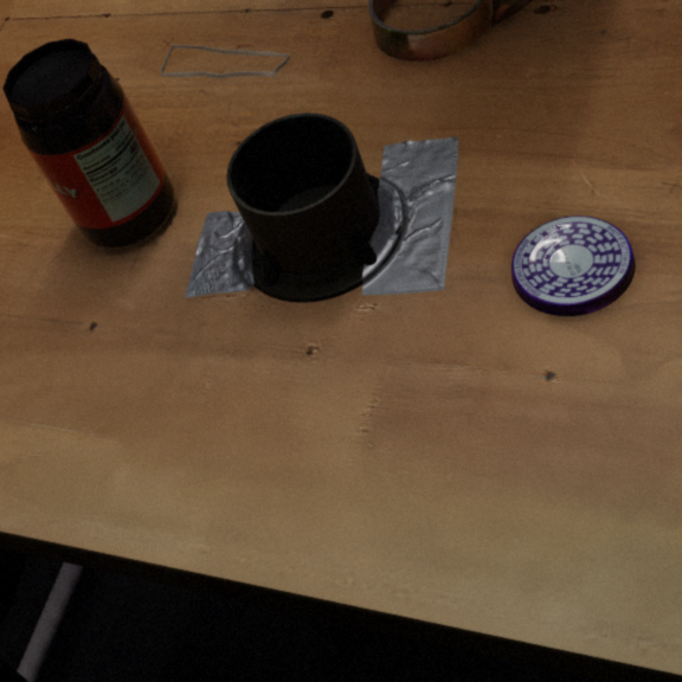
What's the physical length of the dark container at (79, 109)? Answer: 14.0 cm
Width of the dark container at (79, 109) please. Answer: 7.1 cm
